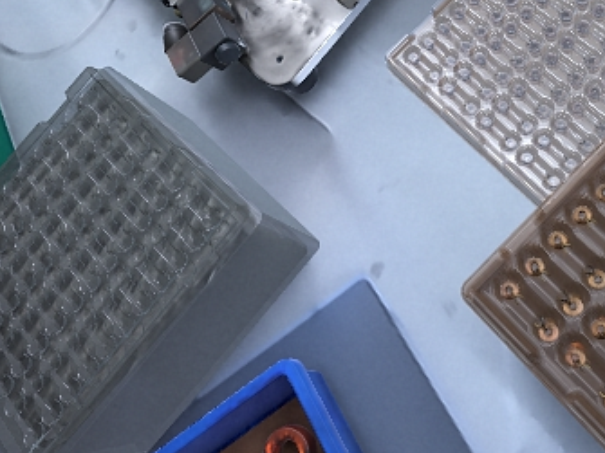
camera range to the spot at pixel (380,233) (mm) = 472
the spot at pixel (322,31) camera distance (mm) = 488
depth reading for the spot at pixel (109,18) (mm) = 672
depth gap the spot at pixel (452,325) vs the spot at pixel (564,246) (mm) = 149
